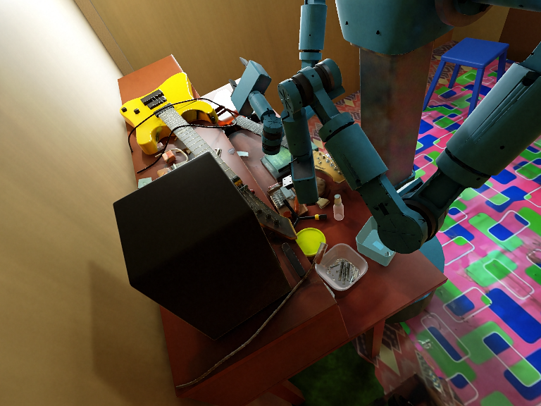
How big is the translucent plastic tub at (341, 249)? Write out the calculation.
True size ≈ 11.8 cm
Opposite edges: (326, 281), (356, 252)
Apparent size = √((356 - 326)² + (281 - 252)²) = 42 px
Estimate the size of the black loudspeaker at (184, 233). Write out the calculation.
True size ≈ 28.0 cm
Opposite edges: (154, 179), (235, 326)
Apparent size = √((235 - 154)² + (326 - 179)²) = 168 px
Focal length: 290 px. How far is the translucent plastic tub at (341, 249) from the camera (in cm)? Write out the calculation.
Depth = focal length × true size / apparent size = 290 × 11.8 / 42 = 81.5 cm
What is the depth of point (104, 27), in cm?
159.2
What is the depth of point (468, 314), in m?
1.393
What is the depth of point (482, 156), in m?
0.382
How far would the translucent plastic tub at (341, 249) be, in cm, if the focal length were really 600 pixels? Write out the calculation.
Depth = focal length × true size / apparent size = 600 × 11.8 / 42 = 168.6 cm
